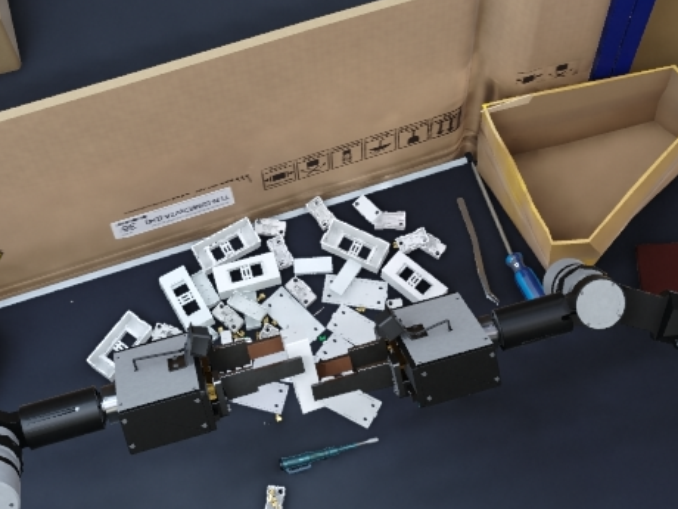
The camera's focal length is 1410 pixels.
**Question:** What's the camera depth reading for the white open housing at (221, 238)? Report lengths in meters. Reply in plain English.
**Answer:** The depth of the white open housing at (221, 238) is 1.76 m.

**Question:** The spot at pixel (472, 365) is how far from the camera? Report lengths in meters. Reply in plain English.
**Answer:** The spot at pixel (472, 365) is at a depth of 1.35 m.

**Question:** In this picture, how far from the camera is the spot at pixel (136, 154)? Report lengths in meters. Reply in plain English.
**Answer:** From the lens, the spot at pixel (136, 154) is about 1.53 m away.

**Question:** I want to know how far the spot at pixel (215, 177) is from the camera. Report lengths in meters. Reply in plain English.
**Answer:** From the look of it, the spot at pixel (215, 177) is 1.64 m from the camera.

